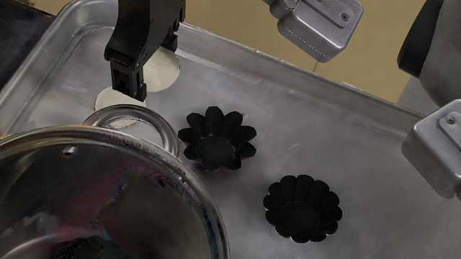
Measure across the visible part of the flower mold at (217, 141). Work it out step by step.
True span ≈ 5.4 cm
Edge pixels: (217, 107), (217, 169)
Span in pixels = 169 - 107 = 62 px
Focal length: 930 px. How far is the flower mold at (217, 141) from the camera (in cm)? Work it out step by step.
Distance = focal length × true span / span in pixels = 930 × 5.4 / 62 = 81.0 cm
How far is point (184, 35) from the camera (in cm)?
84.2
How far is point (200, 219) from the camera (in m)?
0.632
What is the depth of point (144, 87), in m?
0.709
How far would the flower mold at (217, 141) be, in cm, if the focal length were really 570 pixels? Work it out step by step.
Distance = focal length × true span / span in pixels = 570 × 5.4 / 62 = 49.6 cm
